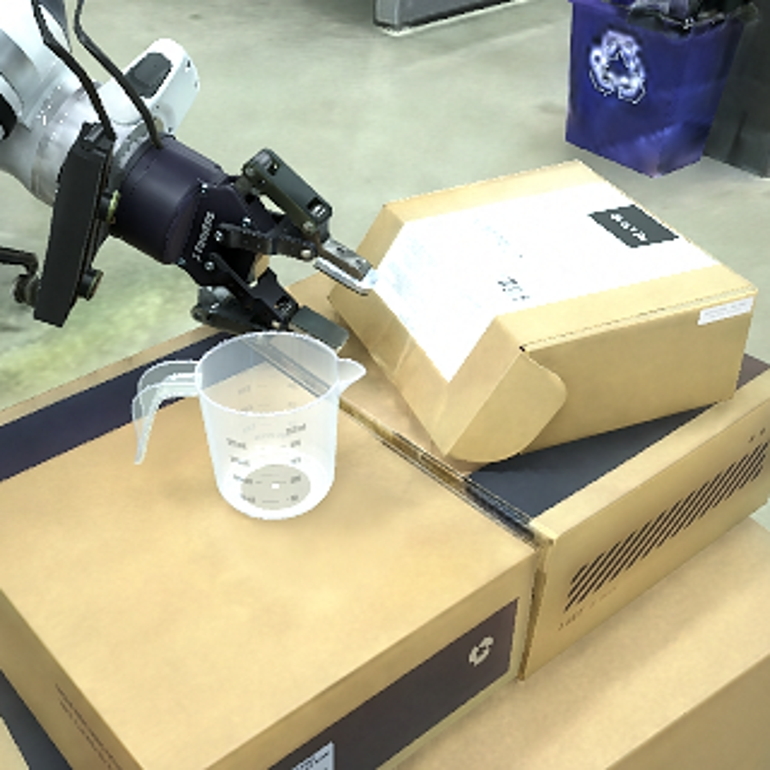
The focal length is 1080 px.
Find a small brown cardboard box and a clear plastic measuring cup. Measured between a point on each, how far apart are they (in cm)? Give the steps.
Small brown cardboard box: pixel (532, 333), depth ≈ 62.2 cm
Clear plastic measuring cup: pixel (294, 419), depth ≈ 57.0 cm
Gap in the image plane ≈ 14.6 cm
Depth gap = 62.2 - 57.0 = 5.2 cm
Total distance = sqrt(gap in the image plane^2 + depth gap^2) = sqrt(14.6^2 + 5.2^2) = 15.5 cm
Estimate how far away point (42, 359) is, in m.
2.026
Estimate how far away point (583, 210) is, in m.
0.737
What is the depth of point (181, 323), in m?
2.122
